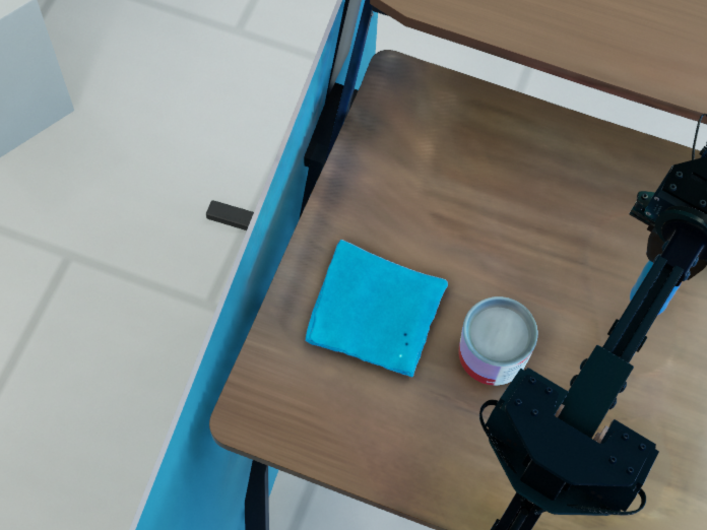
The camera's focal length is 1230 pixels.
depth to the folded blue cloth located at column 378, row 304: 114.0 cm
depth order the can located at column 495, row 332 vs the point at column 569, row 497 - farther: the can located at column 495, row 332
line length the can located at column 495, row 332 to the folded blue cloth located at column 378, row 304: 11.7 cm
spatial distance the point at column 622, row 67 to the point at column 669, row 477: 37.1 cm
depth to the point at column 669, row 477: 108.6 cm
line length the point at column 252, row 529 to the point at column 50, row 105: 83.0 cm
3D dist the point at column 569, row 497 to the point at column 690, row 463: 36.5 cm
